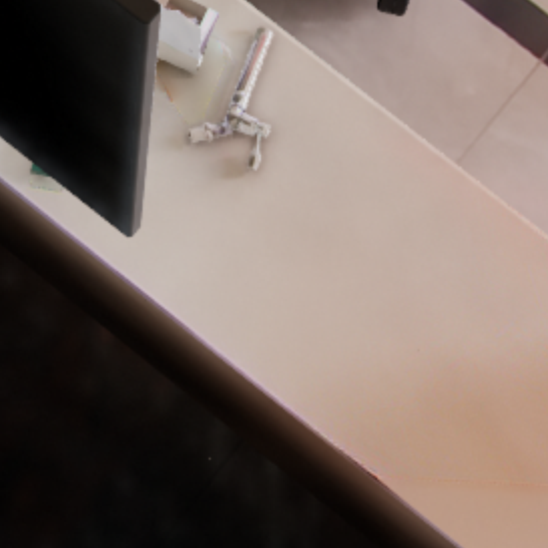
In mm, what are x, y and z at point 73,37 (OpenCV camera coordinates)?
(-184, -217, 1743)

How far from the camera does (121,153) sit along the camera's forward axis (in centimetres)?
194.7

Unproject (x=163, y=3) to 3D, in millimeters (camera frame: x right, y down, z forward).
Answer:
(-154, -377, 2631)

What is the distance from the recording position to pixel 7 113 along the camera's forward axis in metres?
2.121

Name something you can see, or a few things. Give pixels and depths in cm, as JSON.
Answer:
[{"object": "chrome tap", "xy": [235, 107], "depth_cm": 266.5}]

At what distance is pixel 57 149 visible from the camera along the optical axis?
210.2 cm

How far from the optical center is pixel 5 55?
76.37 inches

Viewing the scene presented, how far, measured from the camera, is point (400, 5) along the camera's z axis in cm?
306.2

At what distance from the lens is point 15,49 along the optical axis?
1.899m

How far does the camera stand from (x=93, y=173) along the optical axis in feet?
6.834

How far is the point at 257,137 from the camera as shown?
8.733ft
